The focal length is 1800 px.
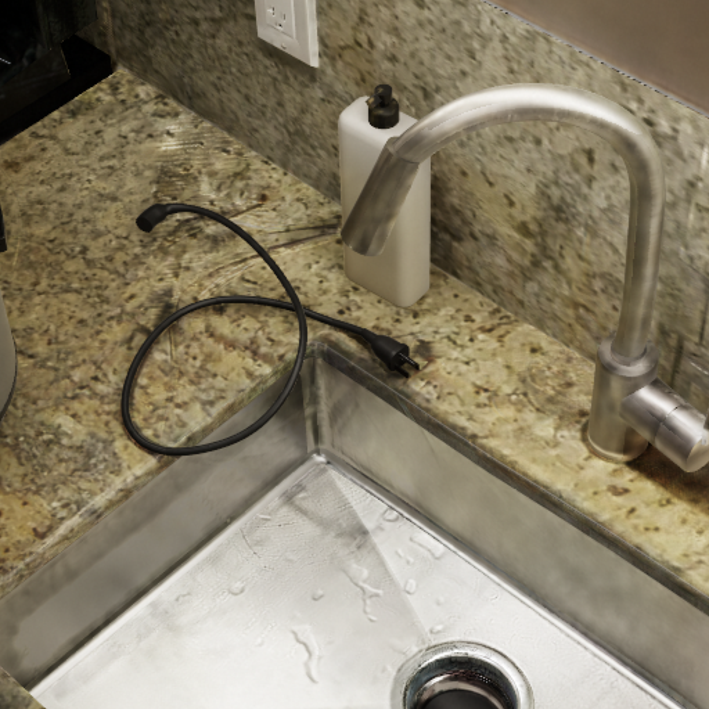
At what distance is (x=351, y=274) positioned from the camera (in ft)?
5.081

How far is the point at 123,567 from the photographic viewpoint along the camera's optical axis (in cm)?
147.5

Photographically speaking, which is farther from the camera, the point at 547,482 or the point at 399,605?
the point at 399,605

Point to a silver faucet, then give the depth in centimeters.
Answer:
(633,409), 135.8 centimeters

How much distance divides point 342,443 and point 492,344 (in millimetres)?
175

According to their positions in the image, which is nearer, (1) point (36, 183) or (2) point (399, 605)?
(2) point (399, 605)

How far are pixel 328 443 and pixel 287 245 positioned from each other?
0.180 metres

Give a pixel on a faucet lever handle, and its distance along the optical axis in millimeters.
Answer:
(690, 439), 1329 millimeters

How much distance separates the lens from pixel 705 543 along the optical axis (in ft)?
4.468

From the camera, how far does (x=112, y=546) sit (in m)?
1.446

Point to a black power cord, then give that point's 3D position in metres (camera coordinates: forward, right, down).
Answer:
[384, 344], at (1.479, 0.024, -0.009)

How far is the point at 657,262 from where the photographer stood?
128.3 centimetres

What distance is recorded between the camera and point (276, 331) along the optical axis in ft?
4.985

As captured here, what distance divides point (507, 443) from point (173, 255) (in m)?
0.356

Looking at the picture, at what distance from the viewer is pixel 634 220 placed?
4.122 ft

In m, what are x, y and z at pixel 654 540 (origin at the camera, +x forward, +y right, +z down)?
(1.365, 0.226, 0.141)

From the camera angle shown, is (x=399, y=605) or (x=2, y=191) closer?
(x=399, y=605)

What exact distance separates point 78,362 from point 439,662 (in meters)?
0.390

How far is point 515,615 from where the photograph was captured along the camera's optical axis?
4.930 ft

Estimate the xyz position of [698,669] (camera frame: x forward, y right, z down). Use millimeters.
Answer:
(1397, 266, 243)
